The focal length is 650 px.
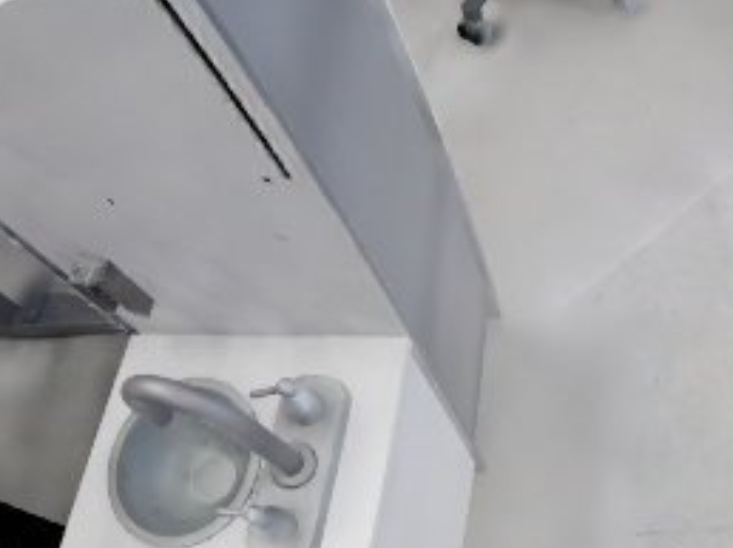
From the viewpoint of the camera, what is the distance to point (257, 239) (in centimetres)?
44.5

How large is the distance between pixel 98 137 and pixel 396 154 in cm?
28.1

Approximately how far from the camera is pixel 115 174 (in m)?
0.398

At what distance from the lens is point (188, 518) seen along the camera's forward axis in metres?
0.563

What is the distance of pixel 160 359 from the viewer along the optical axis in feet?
2.019

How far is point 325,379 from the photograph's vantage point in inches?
20.71

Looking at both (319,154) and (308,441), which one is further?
(308,441)

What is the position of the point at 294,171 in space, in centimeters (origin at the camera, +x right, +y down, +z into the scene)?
(-4.2, -6.0, 37.3)

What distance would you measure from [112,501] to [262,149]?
1.234ft

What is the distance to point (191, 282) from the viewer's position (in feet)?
1.703

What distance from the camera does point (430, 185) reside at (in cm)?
67.7

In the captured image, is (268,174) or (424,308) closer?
(268,174)

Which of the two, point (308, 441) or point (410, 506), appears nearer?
point (308, 441)

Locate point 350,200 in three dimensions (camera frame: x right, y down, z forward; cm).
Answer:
(-1.1, -5.3, 46.3)

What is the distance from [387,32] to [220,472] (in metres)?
0.446

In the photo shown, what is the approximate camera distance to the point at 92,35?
292 mm

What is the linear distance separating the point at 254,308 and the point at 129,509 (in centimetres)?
22.3
